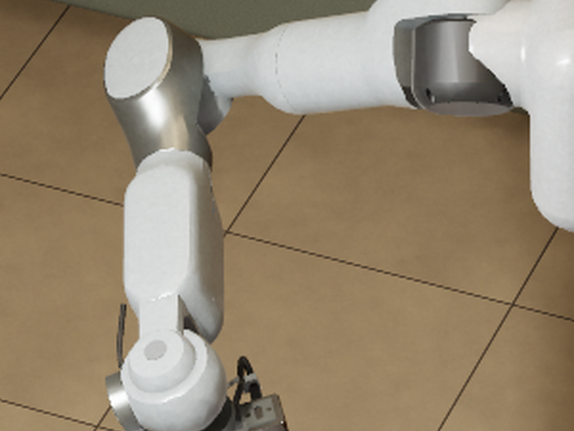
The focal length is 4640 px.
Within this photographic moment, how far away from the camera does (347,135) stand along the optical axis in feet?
20.39

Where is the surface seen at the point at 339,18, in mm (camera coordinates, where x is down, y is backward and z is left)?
(-182, -4298, -49)

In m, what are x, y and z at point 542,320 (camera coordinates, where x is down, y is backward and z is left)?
(0.134, -5.916, -0.325)

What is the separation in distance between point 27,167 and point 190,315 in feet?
6.43

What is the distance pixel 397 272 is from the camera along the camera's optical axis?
6.00m

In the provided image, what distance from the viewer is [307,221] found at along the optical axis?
6081 mm

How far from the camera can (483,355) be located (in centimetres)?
587.0

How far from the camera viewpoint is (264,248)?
6.04 metres

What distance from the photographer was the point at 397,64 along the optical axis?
4.22 metres

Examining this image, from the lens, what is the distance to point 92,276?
19.721 feet

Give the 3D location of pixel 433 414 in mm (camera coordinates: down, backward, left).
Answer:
(248, -5789, -183)

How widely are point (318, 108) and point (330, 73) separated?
53mm

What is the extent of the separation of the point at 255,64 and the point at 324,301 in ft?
5.39

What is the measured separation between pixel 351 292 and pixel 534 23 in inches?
71.72

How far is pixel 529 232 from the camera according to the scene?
6.05 meters

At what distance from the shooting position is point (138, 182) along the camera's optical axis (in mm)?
4319
